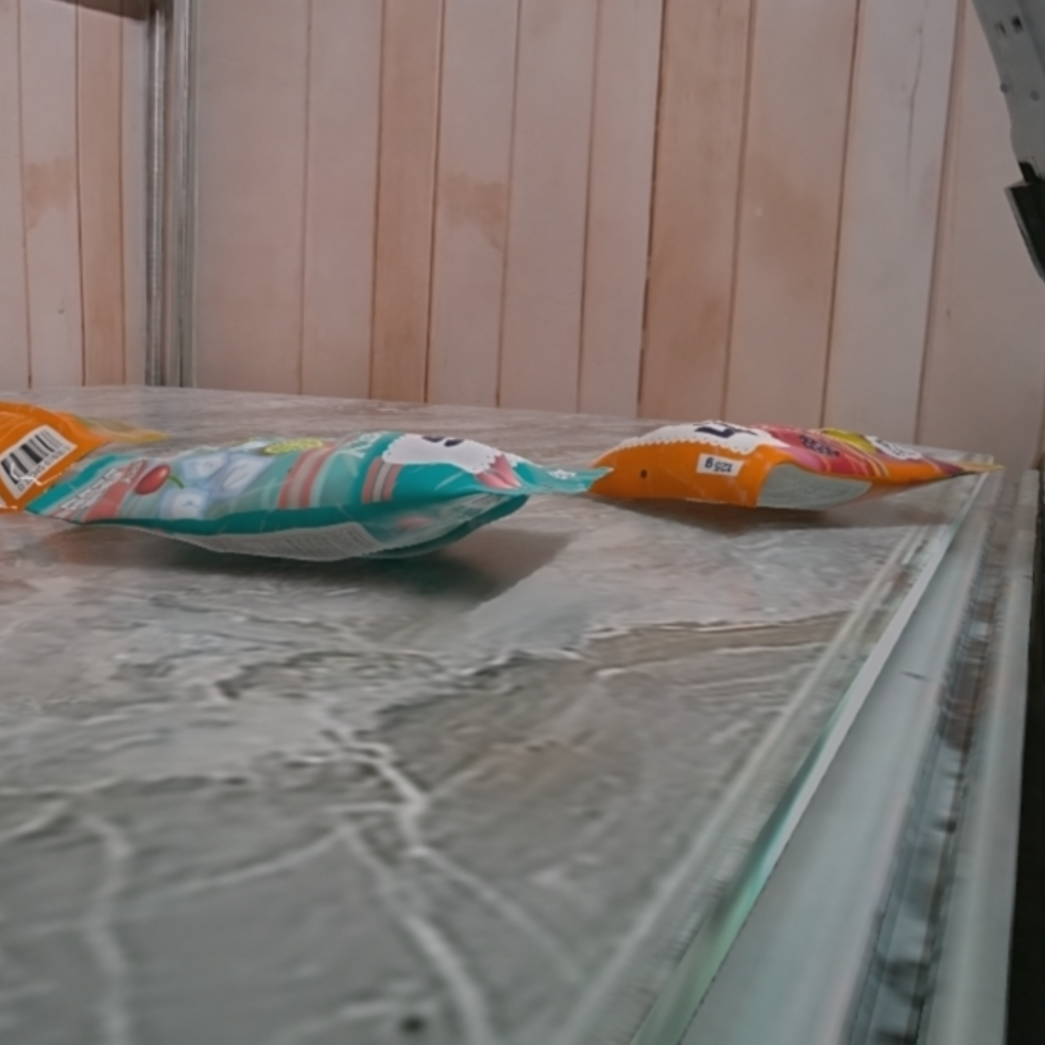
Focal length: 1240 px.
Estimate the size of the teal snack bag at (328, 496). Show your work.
Real size ≈ 17.1 cm
Endpoints: (29, 503), (587, 490)
Size in pixels = √((587 - 29)² + (503 - 490)²) = 558 px
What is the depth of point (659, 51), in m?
0.96
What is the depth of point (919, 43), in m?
0.87
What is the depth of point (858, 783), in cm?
26.3
